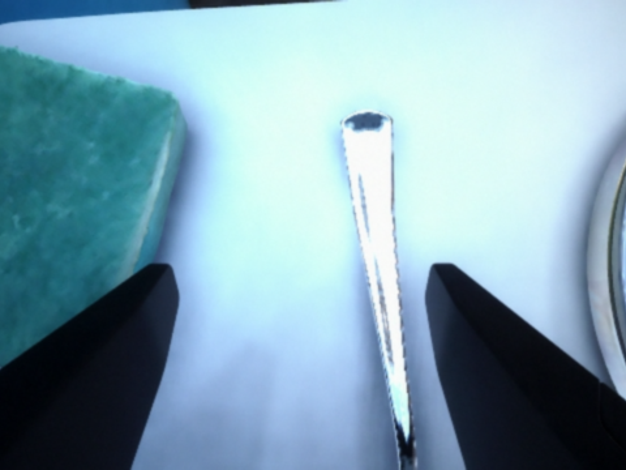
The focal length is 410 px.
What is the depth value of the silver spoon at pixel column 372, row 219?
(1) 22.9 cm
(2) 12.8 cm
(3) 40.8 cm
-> (2)
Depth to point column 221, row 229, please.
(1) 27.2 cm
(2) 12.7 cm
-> (2)
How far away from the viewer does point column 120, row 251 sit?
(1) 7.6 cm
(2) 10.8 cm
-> (2)
